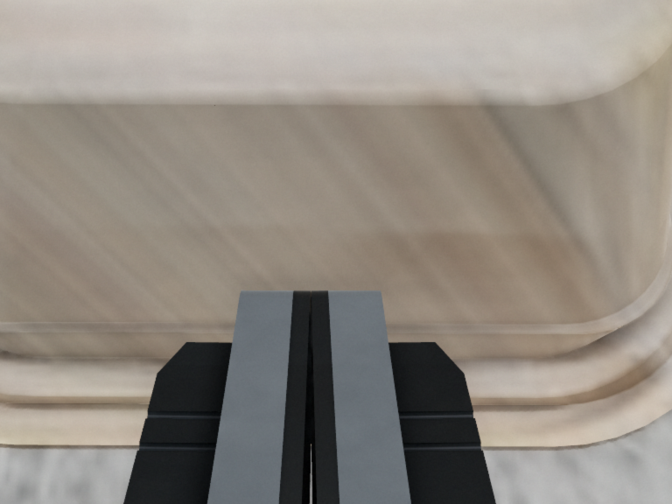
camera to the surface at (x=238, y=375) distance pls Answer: approximately 3.3 inches
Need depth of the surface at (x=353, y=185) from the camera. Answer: approximately 4.1 inches
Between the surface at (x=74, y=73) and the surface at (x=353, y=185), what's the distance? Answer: approximately 1.2 inches
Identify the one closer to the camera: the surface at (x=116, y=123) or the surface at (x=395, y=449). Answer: the surface at (x=395, y=449)
